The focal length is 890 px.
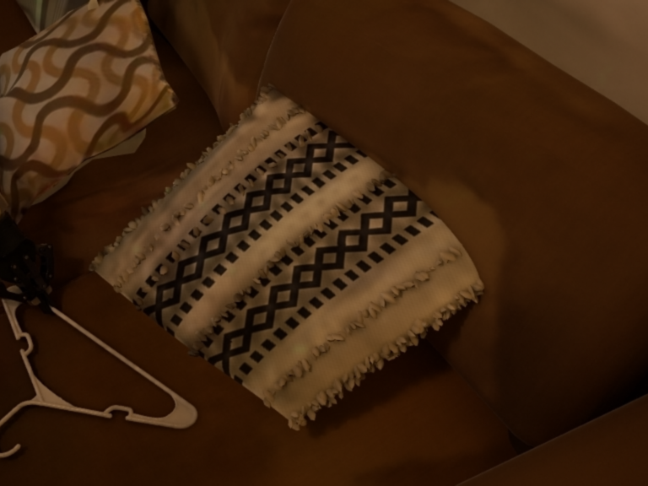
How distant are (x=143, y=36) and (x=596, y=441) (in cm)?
97.5

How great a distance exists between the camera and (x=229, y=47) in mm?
1557

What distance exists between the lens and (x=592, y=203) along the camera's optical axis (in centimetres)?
111.4

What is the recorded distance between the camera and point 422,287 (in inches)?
49.50

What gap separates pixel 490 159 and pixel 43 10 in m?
1.11

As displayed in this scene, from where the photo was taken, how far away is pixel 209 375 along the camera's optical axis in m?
1.39

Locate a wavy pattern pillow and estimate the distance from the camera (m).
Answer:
(85, 88), 1.514 m

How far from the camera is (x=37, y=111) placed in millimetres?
1528

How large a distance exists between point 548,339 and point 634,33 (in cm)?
58.7

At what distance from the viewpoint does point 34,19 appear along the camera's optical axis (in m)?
1.90

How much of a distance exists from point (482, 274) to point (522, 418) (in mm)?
223

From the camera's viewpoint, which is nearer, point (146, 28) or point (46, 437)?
point (46, 437)

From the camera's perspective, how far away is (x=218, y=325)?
4.240ft

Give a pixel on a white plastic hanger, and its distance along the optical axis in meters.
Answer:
(184, 418), 1.332 meters

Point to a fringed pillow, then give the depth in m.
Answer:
(305, 277), 1.276 m

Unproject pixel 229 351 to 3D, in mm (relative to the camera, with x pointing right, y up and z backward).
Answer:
(-137, -158, -1286)

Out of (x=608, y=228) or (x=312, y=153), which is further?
(x=312, y=153)

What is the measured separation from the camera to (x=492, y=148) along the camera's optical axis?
3.952ft

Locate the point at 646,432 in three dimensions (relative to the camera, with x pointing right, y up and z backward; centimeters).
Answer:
(39.3, -23.1, -109.4)

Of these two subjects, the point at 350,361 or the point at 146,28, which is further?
the point at 146,28
